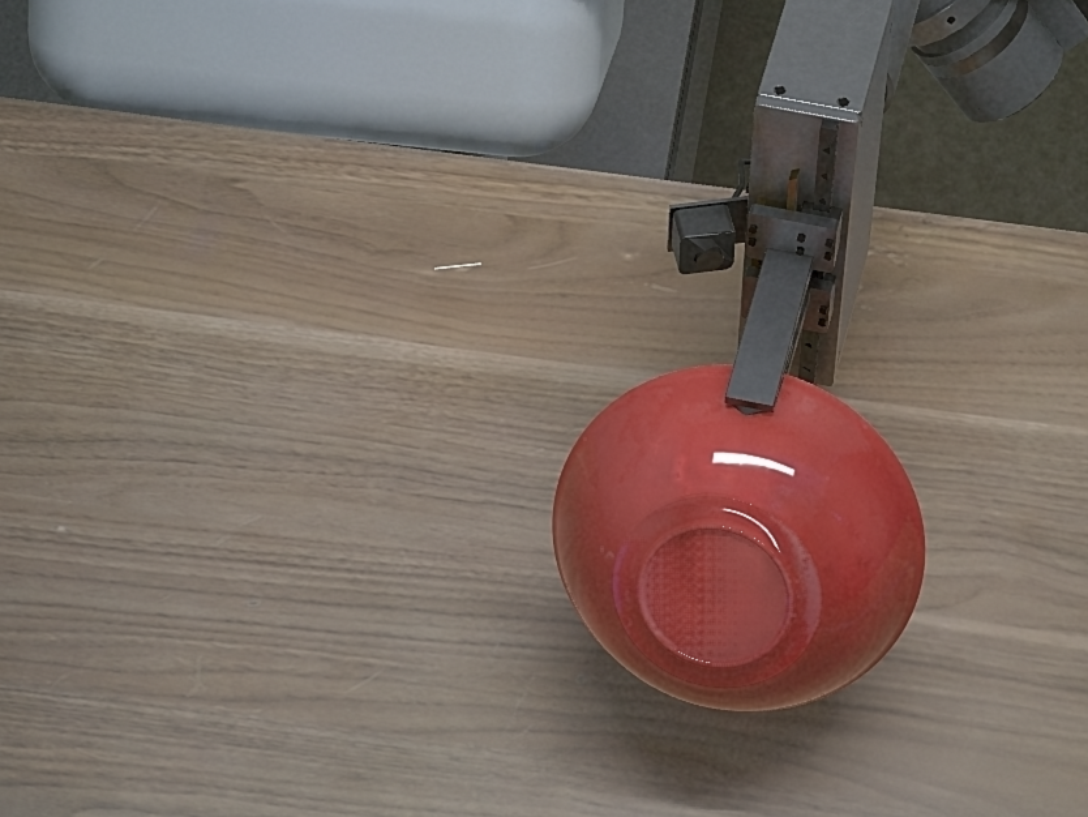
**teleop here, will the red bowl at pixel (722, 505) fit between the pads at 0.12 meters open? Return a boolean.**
False

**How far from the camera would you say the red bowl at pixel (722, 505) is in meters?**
The depth of the red bowl at pixel (722, 505) is 1.60 meters.

